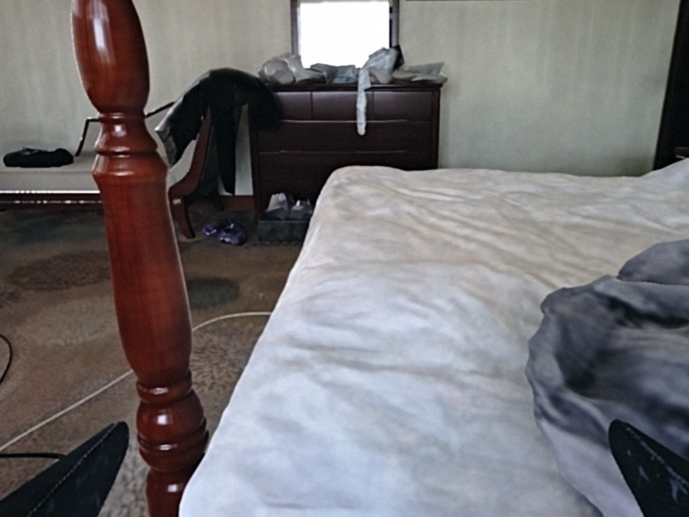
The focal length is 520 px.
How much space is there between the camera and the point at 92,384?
1.630 metres

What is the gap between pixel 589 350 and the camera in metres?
0.490

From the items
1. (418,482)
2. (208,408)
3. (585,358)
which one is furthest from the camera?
(208,408)

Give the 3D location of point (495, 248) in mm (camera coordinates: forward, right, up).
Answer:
(936, 276, 18)

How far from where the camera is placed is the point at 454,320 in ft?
2.228

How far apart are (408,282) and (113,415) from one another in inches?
43.32

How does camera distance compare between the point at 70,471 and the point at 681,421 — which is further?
the point at 681,421

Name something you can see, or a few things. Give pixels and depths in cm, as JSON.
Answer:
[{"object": "reddish-brown wooden clothes stand", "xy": [145, 325], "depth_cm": 65.5}]

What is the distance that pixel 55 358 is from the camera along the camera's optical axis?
1.782m

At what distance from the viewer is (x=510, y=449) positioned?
0.458 meters

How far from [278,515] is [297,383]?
0.559 feet

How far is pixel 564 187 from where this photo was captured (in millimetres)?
1511

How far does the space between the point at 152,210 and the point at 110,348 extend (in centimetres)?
141.3

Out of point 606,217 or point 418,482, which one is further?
point 606,217

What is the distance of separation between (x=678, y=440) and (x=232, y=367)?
1.497 meters

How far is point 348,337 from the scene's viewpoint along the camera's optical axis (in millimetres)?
645

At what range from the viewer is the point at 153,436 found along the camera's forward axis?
2.353 feet

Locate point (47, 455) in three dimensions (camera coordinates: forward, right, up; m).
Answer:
(1.331, -0.744, -0.492)
